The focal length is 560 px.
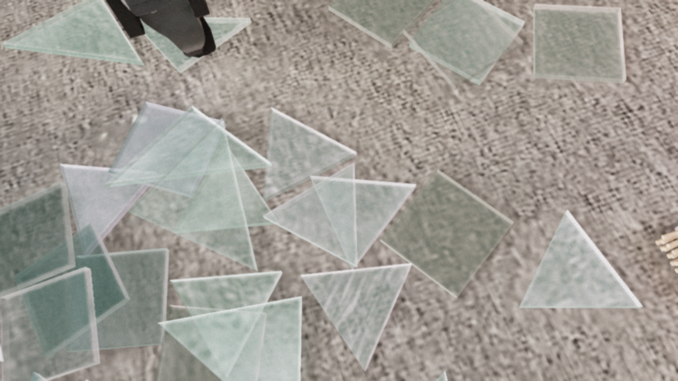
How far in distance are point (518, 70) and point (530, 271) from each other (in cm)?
12.1

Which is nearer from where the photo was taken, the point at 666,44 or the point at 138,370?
the point at 138,370

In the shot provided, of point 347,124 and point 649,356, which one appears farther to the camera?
point 347,124

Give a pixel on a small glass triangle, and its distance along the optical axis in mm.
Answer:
(312, 221), 295 mm

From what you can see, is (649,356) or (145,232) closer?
(649,356)

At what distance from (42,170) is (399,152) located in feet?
0.683

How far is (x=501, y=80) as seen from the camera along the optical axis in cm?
33.0

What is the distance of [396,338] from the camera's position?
0.280m

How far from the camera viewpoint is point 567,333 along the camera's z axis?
0.274 meters

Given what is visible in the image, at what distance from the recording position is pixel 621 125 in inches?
12.35

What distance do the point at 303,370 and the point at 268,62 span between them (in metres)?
0.183

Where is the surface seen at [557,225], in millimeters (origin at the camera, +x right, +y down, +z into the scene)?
(114, 18, 295)

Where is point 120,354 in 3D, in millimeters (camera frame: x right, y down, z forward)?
(-111, 83, 287)

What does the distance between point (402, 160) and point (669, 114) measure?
150 millimetres

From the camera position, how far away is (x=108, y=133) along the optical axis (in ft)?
1.105

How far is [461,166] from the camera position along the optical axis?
0.312 metres

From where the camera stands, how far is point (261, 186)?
31.6 cm

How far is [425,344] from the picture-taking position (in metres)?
0.277

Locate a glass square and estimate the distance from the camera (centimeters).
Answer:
(450, 220), 29.5 centimeters
